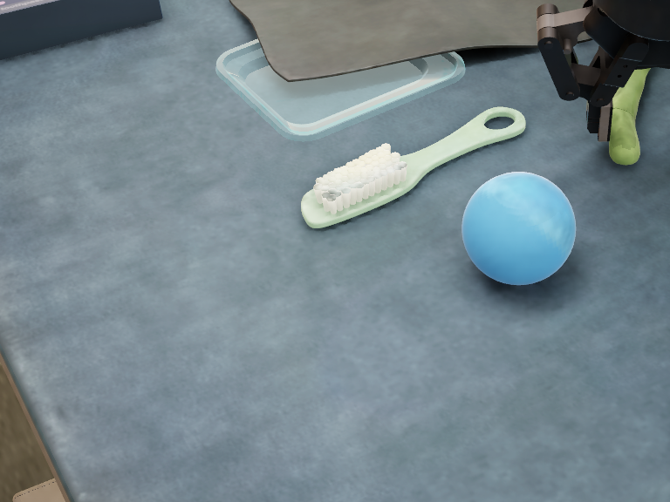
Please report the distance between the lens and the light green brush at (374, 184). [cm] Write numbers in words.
Ninety-one centimetres.
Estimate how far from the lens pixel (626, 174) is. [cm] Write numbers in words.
Ninety-three centimetres.
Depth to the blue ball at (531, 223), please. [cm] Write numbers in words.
Eighty-two centimetres.
